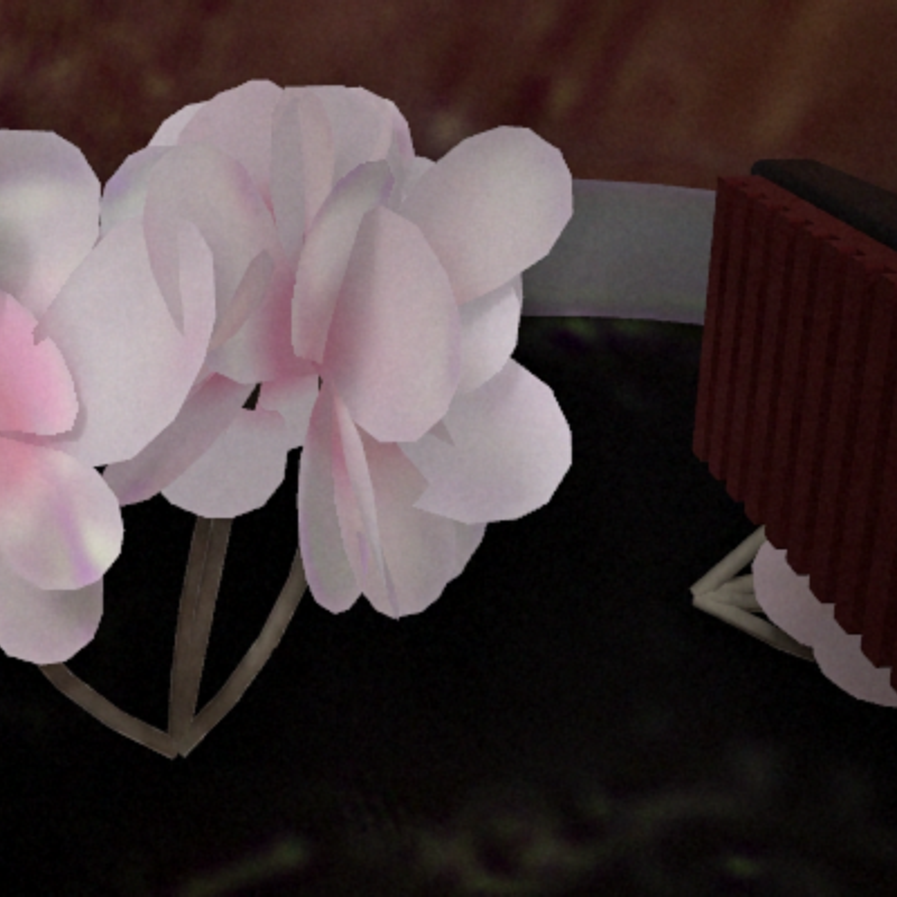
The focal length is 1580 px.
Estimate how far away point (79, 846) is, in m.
0.149
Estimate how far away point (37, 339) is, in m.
0.126
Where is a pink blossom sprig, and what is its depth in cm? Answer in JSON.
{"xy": [348, 283], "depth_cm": 13.1}
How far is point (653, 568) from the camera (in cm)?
15.7
